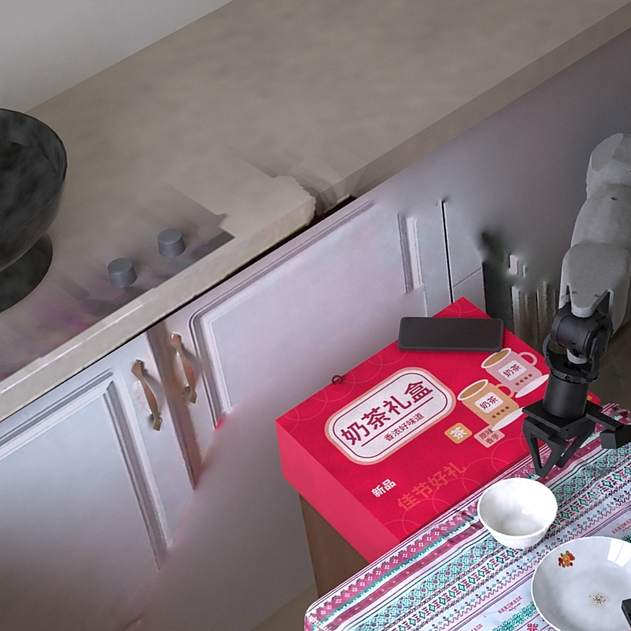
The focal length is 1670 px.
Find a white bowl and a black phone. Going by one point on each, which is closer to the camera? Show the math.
White bowl: at (519, 505), depth ≈ 235.5 cm
Black phone: at (433, 336), depth ≈ 266.2 cm
Compare the depths: 235.5 < 266.2
Answer: white bowl
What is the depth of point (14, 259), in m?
2.304
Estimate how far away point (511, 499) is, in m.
2.353
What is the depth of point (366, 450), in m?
2.499
